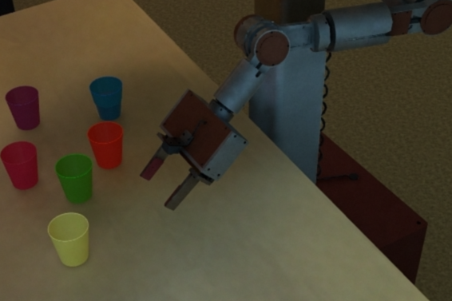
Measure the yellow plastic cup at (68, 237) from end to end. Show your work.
Real size ≈ 10.0 cm
Endpoints: (68, 213), (68, 265)
Size in pixels = 265 - 213 = 52 px
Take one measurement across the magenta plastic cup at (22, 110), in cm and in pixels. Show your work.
Real size ≈ 10.3 cm
Endpoints: (20, 86), (25, 129)
Size in pixels = sqrt((25 - 20)^2 + (129 - 86)^2) = 43 px
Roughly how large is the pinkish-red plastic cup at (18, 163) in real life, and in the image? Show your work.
Real size ≈ 10.4 cm
Endpoints: (17, 141), (20, 189)
Size in pixels = sqrt((20 - 17)^2 + (189 - 141)^2) = 48 px
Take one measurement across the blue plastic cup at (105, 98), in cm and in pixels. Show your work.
Real size ≈ 10.3 cm
Endpoints: (105, 76), (105, 120)
Size in pixels = 120 - 76 = 44 px
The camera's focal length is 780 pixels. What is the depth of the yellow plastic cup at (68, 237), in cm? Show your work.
Depth = focal length * real size / size in pixels = 780 * 10.0 / 52 = 150.0 cm
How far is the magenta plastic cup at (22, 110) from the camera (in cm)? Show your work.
Depth = focal length * real size / size in pixels = 780 * 10.3 / 43 = 186.8 cm
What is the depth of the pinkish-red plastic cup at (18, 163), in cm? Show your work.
Depth = focal length * real size / size in pixels = 780 * 10.4 / 48 = 169.0 cm
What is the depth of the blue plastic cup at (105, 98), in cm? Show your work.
Depth = focal length * real size / size in pixels = 780 * 10.3 / 44 = 182.6 cm
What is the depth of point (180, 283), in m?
1.45
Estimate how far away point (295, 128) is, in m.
1.96
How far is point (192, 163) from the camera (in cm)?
127.6
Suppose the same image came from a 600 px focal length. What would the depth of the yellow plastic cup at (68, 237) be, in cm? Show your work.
Depth = focal length * real size / size in pixels = 600 * 10.0 / 52 = 115.4 cm
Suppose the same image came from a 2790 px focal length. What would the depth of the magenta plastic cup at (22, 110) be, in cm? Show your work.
Depth = focal length * real size / size in pixels = 2790 * 10.3 / 43 = 668.3 cm
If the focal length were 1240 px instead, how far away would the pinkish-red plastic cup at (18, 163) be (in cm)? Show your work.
Depth = focal length * real size / size in pixels = 1240 * 10.4 / 48 = 268.7 cm
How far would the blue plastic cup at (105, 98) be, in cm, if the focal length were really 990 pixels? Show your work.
Depth = focal length * real size / size in pixels = 990 * 10.3 / 44 = 231.8 cm
